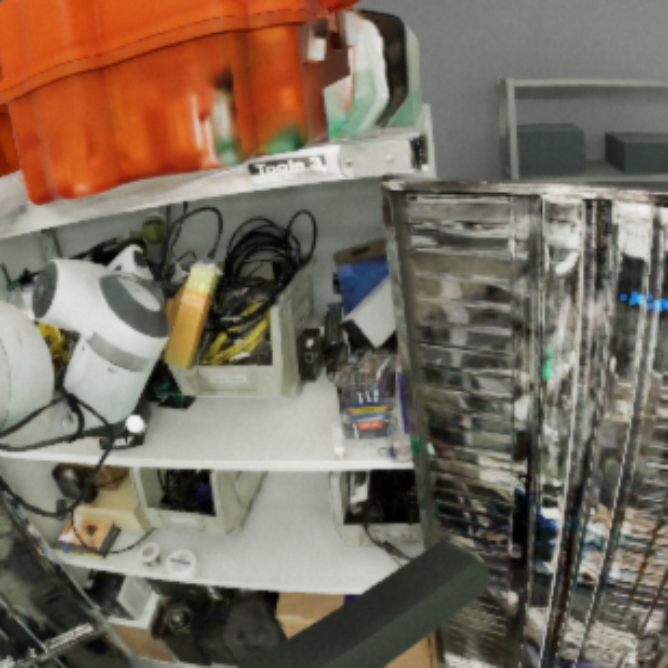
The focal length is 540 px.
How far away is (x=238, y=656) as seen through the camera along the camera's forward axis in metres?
1.12

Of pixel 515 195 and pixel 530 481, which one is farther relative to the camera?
pixel 530 481

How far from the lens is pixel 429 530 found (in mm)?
733

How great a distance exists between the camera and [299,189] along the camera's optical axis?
3.336ft

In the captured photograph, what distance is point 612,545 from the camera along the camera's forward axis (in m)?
0.58

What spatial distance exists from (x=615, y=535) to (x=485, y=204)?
1.434 ft

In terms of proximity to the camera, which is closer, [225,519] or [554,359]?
[554,359]

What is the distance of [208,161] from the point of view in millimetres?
480

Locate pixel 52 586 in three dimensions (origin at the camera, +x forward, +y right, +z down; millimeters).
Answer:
(1046, -666, 571)

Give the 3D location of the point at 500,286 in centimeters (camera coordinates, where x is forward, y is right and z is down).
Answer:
(51.3, 16.3, -4.7)

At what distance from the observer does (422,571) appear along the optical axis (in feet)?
0.90

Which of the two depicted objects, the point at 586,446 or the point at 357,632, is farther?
the point at 586,446

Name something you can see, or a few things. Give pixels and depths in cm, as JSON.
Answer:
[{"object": "orange case", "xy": [219, 14], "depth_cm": 40.2}, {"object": "cabinet door", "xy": [560, 446], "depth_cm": 54.5}]

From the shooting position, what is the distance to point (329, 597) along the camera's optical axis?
1.02 metres

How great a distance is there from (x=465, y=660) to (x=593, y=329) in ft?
2.57

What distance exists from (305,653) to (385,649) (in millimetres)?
41

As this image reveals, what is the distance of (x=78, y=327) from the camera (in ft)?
1.85
